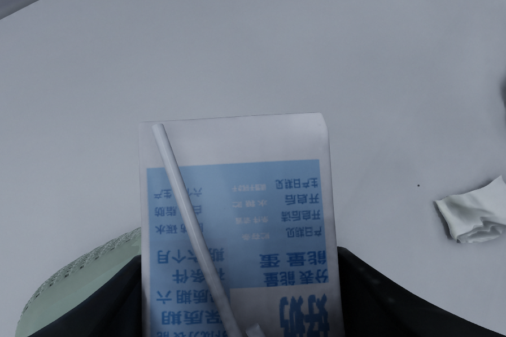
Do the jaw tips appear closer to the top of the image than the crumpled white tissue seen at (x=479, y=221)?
No.
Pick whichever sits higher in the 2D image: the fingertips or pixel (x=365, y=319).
In the 2D image, the fingertips appear higher than pixel (x=365, y=319).
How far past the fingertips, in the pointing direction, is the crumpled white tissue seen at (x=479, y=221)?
The gripper's remaining advance to be level with the crumpled white tissue seen at (x=479, y=221) is 6.1in.
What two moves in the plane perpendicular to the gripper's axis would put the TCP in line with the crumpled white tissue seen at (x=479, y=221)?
The alignment correction needed for the crumpled white tissue seen at (x=479, y=221) in the tool frame is 8.6in to the right and 2.2in down.
